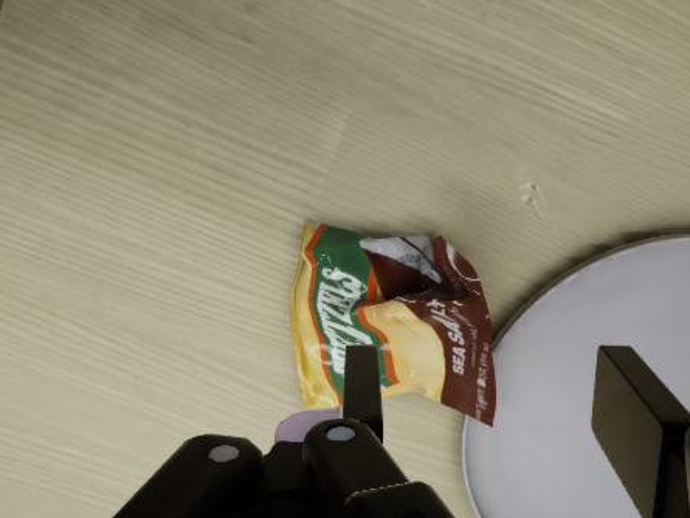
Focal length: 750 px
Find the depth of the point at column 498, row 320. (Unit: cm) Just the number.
46.2
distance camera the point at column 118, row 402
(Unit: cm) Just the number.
46.5
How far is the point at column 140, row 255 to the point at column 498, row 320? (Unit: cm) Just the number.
21.7
